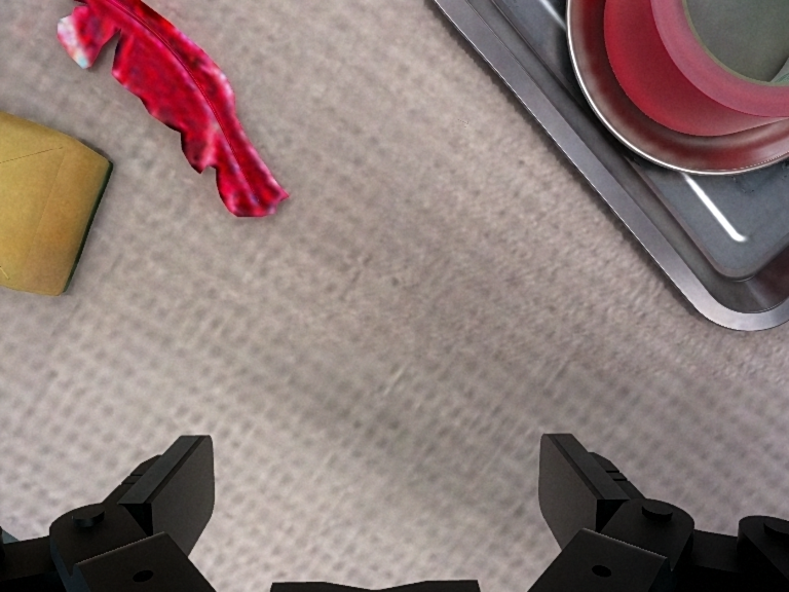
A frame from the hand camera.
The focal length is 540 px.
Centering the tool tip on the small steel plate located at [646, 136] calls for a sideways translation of 12.2 cm right.
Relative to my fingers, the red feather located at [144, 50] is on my left.
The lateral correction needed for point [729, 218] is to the right.
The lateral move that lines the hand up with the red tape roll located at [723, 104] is 13.1 cm right.
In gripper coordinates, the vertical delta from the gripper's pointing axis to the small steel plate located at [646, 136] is 10.3 cm up.
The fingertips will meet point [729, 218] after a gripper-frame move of 16.7 cm right, 6.6 cm up and 11.8 cm forward.
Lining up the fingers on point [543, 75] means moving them 7.4 cm right and 13.0 cm up.
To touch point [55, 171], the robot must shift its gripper 13.5 cm left, 8.5 cm up and 9.5 cm forward.
